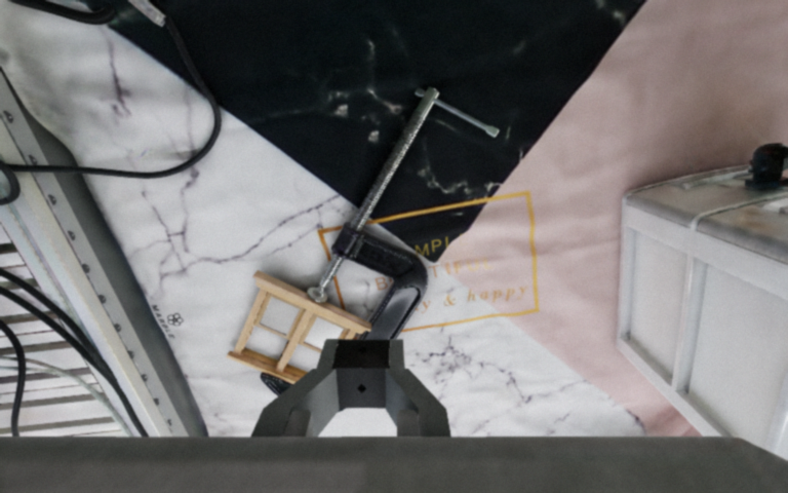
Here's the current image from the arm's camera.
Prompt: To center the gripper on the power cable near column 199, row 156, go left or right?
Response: Left

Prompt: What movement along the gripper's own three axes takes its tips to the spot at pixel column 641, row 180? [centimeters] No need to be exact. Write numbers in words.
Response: Right thirty centimetres, up one centimetre, forward twenty-eight centimetres

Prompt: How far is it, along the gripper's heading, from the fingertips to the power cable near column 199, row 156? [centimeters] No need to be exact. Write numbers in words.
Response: Twenty-seven centimetres

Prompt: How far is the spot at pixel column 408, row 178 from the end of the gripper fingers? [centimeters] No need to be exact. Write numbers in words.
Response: Twenty-eight centimetres

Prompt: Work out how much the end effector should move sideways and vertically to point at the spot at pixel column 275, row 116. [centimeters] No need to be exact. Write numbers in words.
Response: Left twelve centimetres, up eight centimetres

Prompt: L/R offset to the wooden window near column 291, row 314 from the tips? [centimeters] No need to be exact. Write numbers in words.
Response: Left thirteen centimetres

